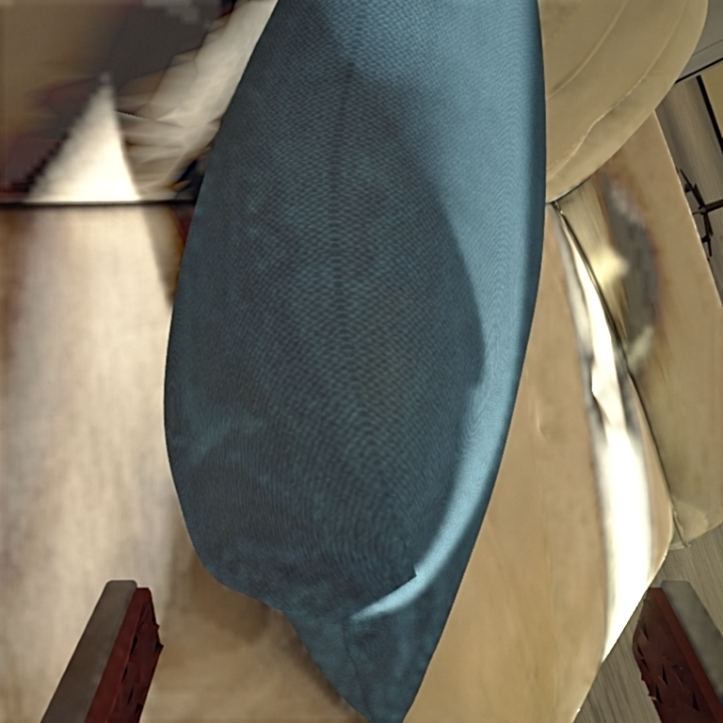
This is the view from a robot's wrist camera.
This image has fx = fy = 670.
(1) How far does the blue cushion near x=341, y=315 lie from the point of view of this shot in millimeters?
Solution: 142 millimeters
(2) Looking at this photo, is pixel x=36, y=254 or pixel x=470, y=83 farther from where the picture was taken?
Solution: Pixel x=36, y=254
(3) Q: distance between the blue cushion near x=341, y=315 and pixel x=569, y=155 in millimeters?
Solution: 858 millimeters
